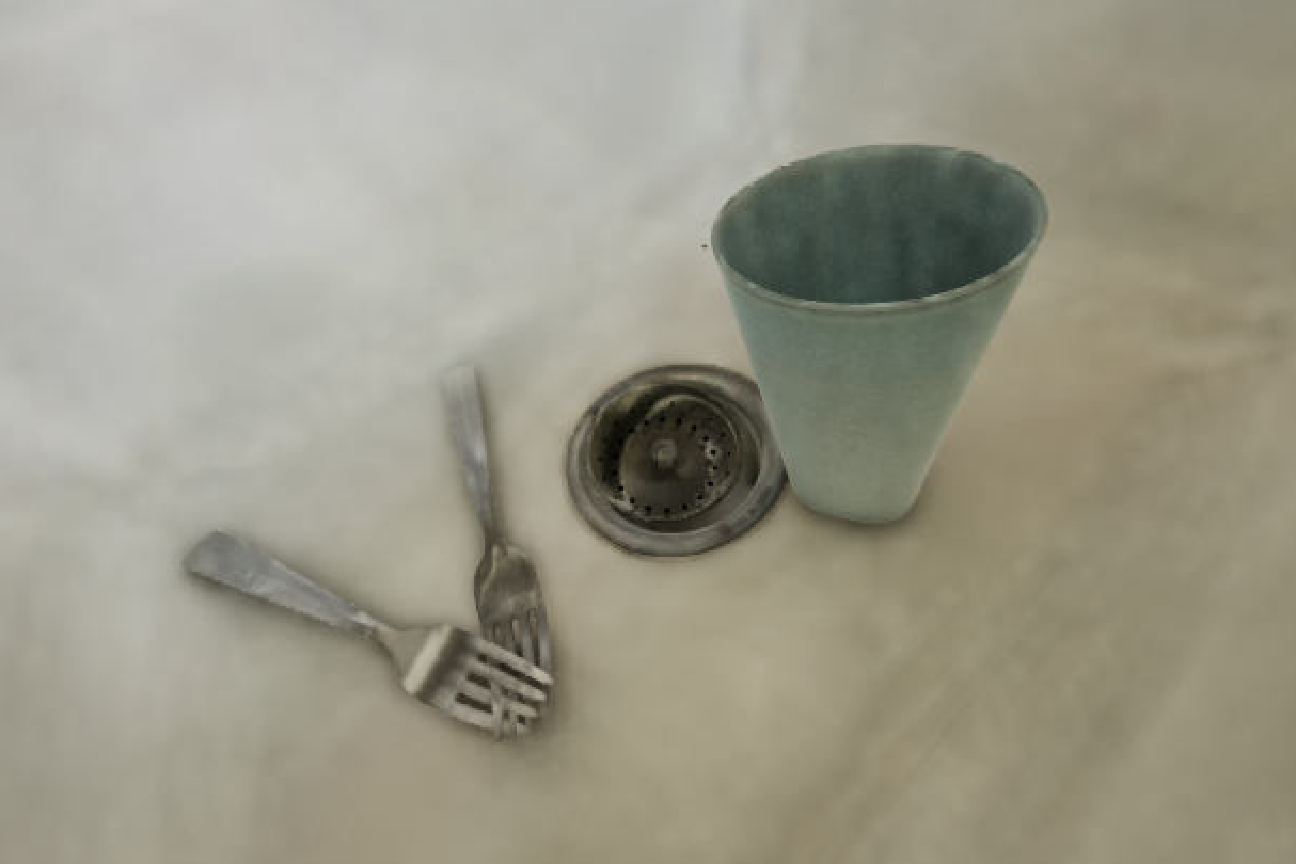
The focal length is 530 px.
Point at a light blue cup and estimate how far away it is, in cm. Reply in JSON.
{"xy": [863, 374], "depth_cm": 14.3}
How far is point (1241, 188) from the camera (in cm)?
23.2
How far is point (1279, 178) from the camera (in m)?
0.222
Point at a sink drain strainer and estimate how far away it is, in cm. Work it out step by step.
Location: (701, 459)
Edge pixels: (585, 453), (742, 453)
Size in pixels = 742 - 585 = 157 px
Actual size ≈ 8.0 cm
Distance from the camera = focal length · actual size / size in pixels = 530 · 8.0 / 157 = 27.0 cm
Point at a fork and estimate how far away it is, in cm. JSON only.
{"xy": [425, 651], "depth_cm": 20.7}
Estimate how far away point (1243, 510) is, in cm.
16.5
